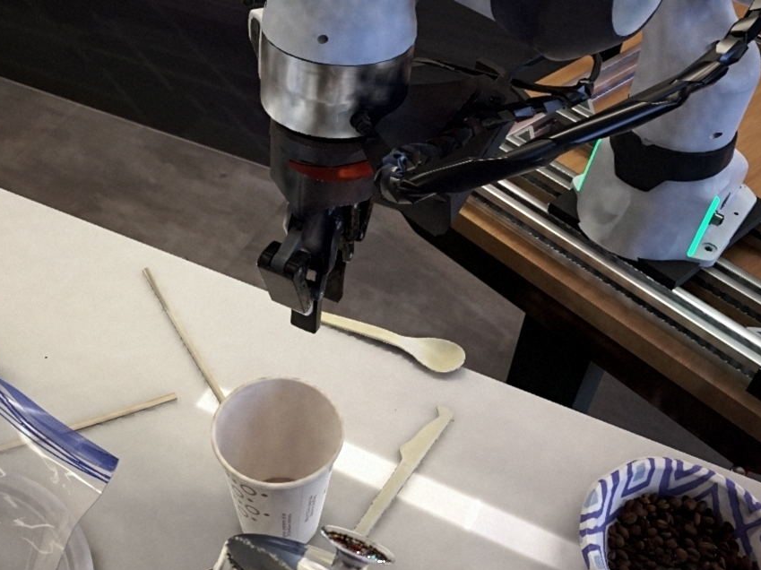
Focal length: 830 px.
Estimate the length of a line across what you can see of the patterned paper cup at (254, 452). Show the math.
Real span ≈ 8.0 cm
Edges: (211, 445), (333, 466)
Apparent span = √((333 - 211)² + (466 - 445)²) = 124 px
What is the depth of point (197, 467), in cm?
65.9
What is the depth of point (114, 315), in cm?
77.2
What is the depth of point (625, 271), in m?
0.912
